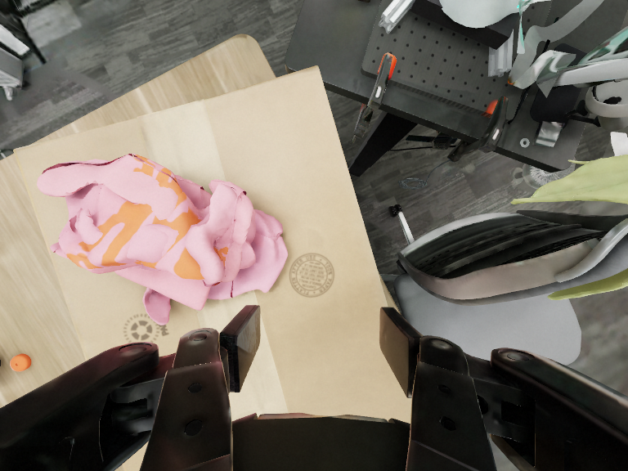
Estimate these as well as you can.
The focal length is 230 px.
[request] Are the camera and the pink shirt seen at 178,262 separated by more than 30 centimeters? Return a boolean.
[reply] false
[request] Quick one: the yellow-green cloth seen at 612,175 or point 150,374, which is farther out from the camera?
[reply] the yellow-green cloth seen at 612,175
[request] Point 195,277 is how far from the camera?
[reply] around 19.7 centimeters
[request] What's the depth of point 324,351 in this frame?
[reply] around 27.2 centimeters
